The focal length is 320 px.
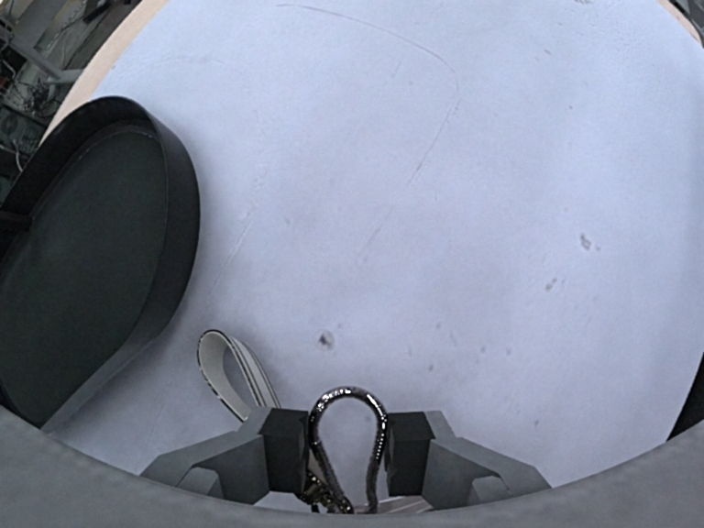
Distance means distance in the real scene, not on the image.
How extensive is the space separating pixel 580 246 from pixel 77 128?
0.313m

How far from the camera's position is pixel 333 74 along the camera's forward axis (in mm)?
151

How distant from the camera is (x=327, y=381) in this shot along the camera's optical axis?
13.9cm

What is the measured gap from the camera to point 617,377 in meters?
0.131

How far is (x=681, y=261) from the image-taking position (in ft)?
0.436

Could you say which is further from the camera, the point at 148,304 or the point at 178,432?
the point at 178,432

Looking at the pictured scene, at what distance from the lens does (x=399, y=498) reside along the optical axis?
8.9 cm

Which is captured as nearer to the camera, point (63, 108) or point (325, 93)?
point (325, 93)

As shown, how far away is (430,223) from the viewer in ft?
0.468

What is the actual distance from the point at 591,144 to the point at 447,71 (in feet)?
0.317

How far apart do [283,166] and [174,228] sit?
60mm

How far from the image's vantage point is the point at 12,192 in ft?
0.417

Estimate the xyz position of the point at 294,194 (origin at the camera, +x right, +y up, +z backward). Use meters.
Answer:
(-0.027, 0.033, -0.147)

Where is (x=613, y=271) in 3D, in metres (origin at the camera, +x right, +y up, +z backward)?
(0.147, -0.004, -0.136)

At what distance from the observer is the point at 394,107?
0.148 m

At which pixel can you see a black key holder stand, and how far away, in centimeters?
[106, 286], 14.5 centimeters

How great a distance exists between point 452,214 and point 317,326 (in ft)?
0.267
